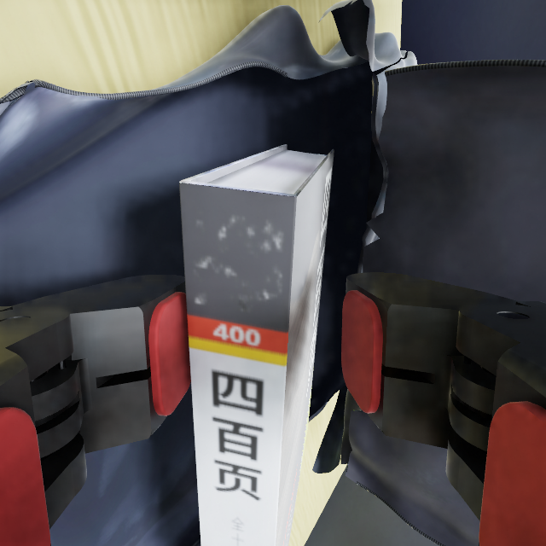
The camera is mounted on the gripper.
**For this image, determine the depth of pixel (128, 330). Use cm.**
approx. 10 cm

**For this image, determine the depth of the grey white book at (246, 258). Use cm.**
approx. 10 cm

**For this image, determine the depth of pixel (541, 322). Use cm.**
approx. 8 cm

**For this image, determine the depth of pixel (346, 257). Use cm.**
approx. 38 cm

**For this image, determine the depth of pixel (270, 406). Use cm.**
approx. 12 cm

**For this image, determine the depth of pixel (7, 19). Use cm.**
approx. 12 cm

